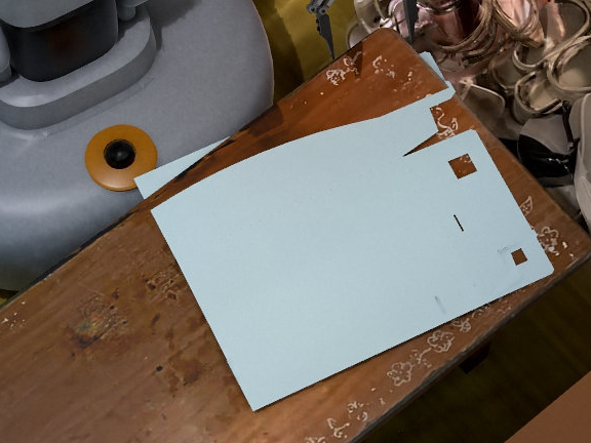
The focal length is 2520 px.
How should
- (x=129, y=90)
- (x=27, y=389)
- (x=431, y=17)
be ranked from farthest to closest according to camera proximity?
1. (x=431, y=17)
2. (x=129, y=90)
3. (x=27, y=389)

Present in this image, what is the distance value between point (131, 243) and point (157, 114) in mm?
223

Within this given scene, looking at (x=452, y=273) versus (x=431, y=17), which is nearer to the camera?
(x=452, y=273)

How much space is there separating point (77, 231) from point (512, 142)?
0.675 m

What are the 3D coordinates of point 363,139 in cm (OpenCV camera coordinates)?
(8.9, -10.6, 329.0)

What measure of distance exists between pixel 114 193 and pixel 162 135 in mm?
102

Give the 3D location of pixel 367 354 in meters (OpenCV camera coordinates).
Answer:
(0.091, 0.167, 3.172)

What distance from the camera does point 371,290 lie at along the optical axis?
320.3cm

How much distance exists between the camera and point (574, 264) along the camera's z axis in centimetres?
323.0

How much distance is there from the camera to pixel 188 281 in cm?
320.7

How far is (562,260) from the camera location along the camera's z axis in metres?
3.231

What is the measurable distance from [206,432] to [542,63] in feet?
2.664

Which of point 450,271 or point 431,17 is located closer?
point 450,271

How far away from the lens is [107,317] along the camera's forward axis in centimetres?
319.5

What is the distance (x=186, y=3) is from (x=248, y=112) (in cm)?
17.5

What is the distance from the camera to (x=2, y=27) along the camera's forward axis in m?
3.213

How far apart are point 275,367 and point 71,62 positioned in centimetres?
48.8

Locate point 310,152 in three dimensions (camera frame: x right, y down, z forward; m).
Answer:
(0.019, -0.090, 3.283)

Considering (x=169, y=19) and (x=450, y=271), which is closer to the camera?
(x=450, y=271)

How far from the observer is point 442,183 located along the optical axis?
128.55 inches

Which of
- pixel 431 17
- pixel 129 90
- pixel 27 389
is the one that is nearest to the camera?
pixel 27 389

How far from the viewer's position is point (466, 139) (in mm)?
3293

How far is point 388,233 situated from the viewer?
323.4 cm
